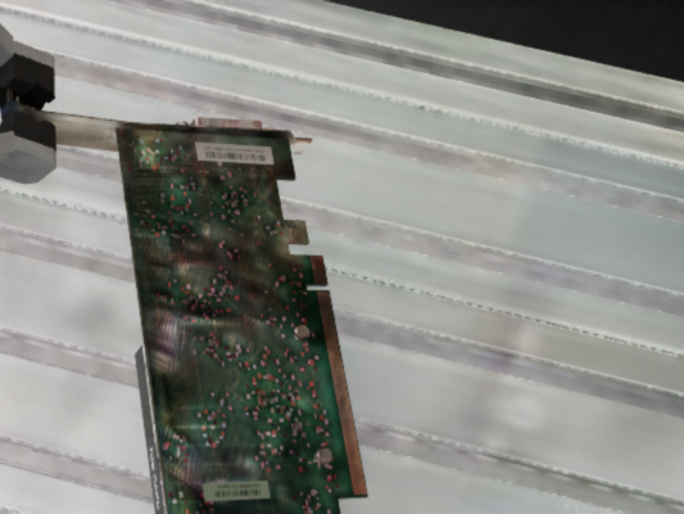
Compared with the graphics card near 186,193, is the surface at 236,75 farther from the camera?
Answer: Yes.
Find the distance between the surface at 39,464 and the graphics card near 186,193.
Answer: 4.9 inches.
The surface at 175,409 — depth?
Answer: 18.0 inches.
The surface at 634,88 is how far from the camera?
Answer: 24.1 inches.
